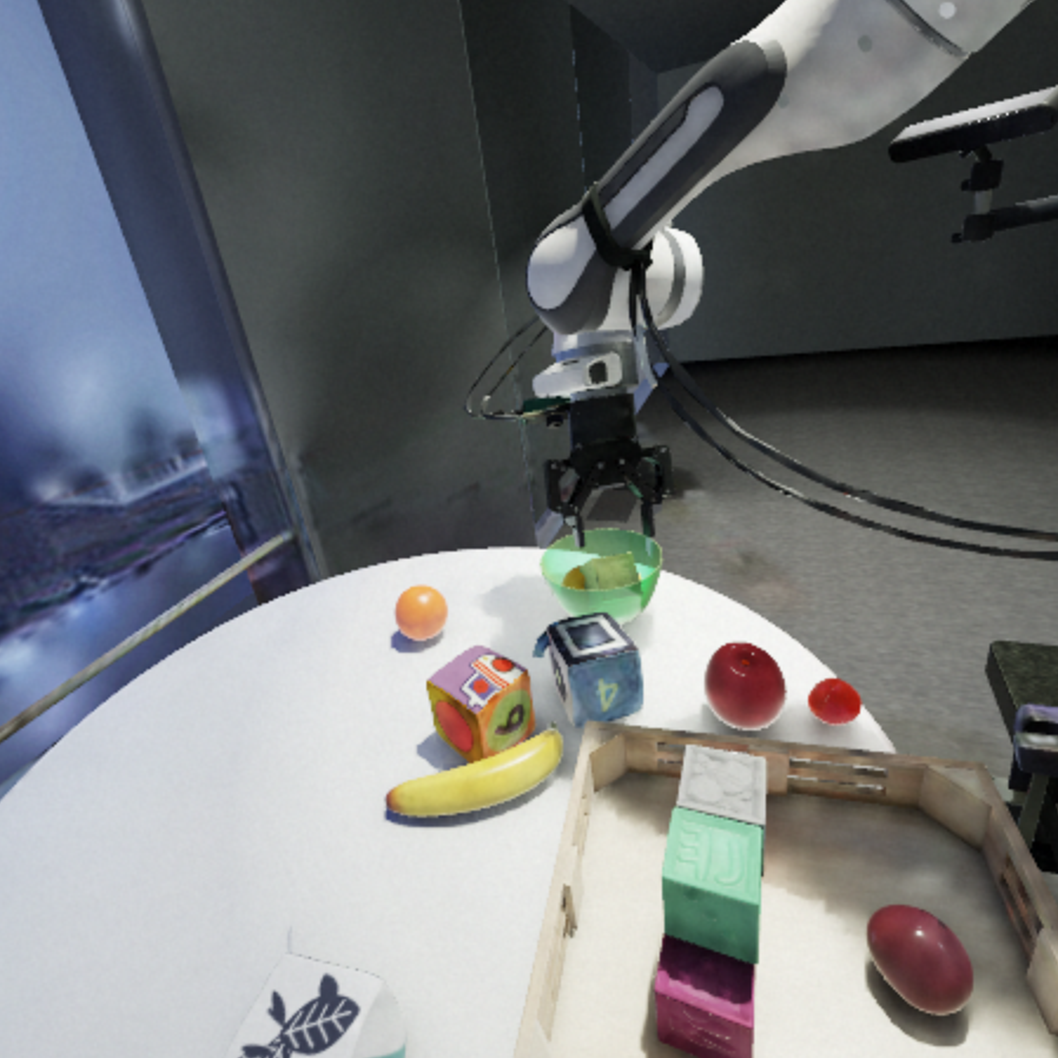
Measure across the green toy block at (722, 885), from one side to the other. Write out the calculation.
Actual size ≈ 5.4 cm
Edges: (662, 885), (760, 885)
Apparent size = 760 - 662 = 98 px
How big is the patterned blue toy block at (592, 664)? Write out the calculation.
Actual size ≈ 11.3 cm
Edges: (565, 617), (621, 715)
Apparent size = √((621 - 565)² + (715 - 617)²) = 113 px
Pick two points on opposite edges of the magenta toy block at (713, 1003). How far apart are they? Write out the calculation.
Actual size ≈ 5.4 cm
Edges: (655, 1002), (753, 1005)
Apparent size = √((753 - 655)² + (1005 - 1002)²) = 98 px
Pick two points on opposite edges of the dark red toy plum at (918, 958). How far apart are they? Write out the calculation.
Actual size ≈ 4.9 cm
Edges: (891, 986), (949, 928)
Apparent size = √((949 - 891)² + (986 - 928)²) = 82 px
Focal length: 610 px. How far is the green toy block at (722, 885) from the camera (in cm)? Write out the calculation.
Distance = focal length · actual size / apparent size = 610 · 5.4 / 98 = 33.6 cm
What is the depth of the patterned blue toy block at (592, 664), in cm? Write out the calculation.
Distance = focal length · actual size / apparent size = 610 · 11.3 / 113 = 61.0 cm
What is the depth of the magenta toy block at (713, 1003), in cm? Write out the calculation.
Distance = focal length · actual size / apparent size = 610 · 5.4 / 98 = 33.6 cm
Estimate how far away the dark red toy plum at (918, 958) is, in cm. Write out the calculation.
Distance = focal length · actual size / apparent size = 610 · 4.9 / 82 = 36.5 cm
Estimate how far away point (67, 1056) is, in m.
0.424
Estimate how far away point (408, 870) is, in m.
0.509
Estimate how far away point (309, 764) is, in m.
0.638
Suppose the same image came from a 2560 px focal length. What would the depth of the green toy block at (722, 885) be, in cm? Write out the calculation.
Distance = focal length · actual size / apparent size = 2560 · 5.4 / 98 = 141.1 cm
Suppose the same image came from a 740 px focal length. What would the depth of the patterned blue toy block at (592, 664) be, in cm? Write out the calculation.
Distance = focal length · actual size / apparent size = 740 · 11.3 / 113 = 74.0 cm
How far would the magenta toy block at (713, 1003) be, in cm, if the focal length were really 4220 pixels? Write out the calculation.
Distance = focal length · actual size / apparent size = 4220 · 5.4 / 98 = 232.5 cm
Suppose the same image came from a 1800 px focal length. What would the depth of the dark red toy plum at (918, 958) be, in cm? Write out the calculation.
Distance = focal length · actual size / apparent size = 1800 · 4.9 / 82 = 107.6 cm
